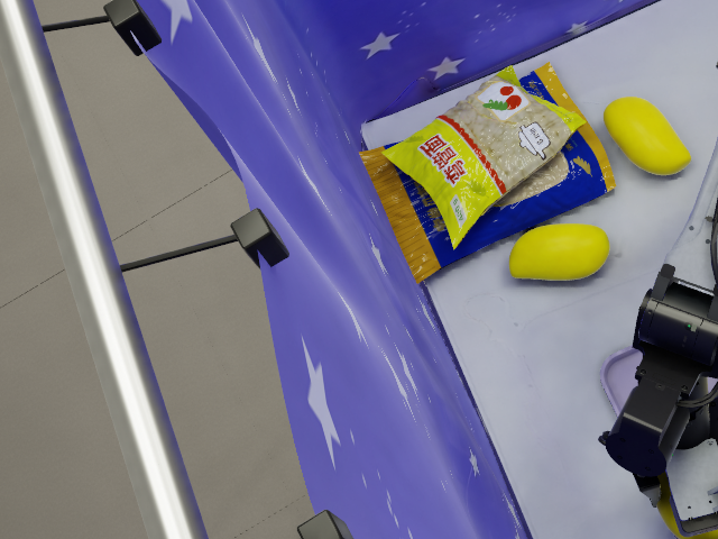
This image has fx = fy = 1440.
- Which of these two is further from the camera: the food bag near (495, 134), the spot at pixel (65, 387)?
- It would be the spot at pixel (65, 387).
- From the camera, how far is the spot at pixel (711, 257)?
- Depth: 1.20m.
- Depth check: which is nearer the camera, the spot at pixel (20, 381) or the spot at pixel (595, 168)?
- It's the spot at pixel (595, 168).
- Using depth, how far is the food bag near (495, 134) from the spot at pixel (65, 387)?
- About 1.21m.
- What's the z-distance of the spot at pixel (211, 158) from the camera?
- It's roughly 2.65m from the lens.
